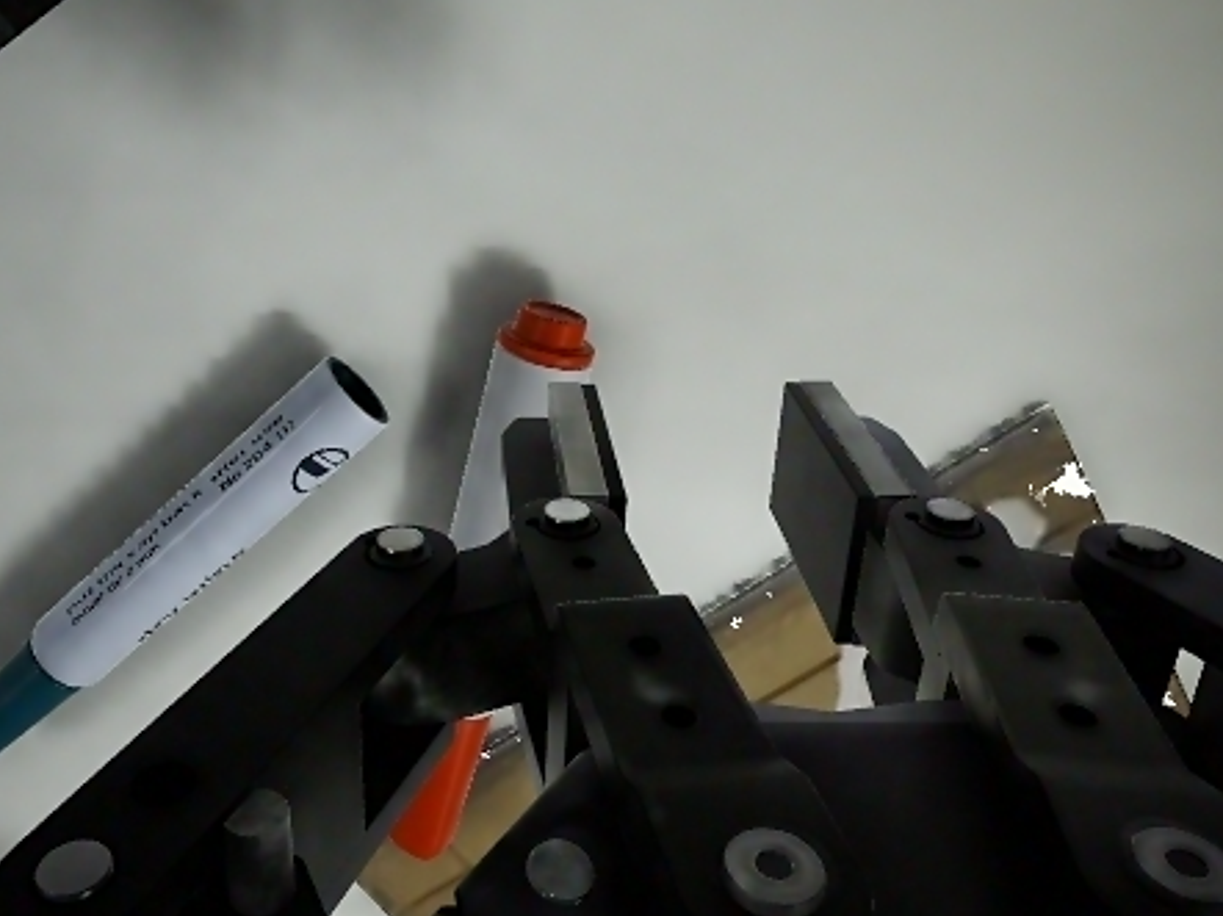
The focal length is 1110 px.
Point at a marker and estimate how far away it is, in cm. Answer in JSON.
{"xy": [200, 546], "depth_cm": 22.8}
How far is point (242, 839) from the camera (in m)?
0.084
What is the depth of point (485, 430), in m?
0.229
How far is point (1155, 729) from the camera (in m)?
0.087
